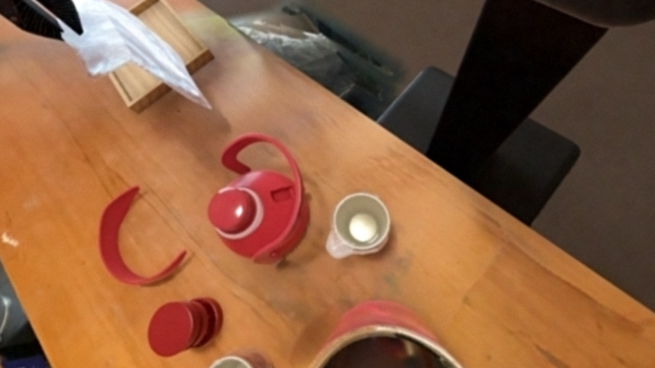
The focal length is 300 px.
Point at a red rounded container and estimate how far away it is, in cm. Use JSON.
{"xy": [286, 220], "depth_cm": 39.6}
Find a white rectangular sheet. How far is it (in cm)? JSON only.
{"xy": [106, 39], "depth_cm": 32.8}
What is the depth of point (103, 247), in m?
0.451
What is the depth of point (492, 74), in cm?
51.2
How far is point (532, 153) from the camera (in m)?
0.934
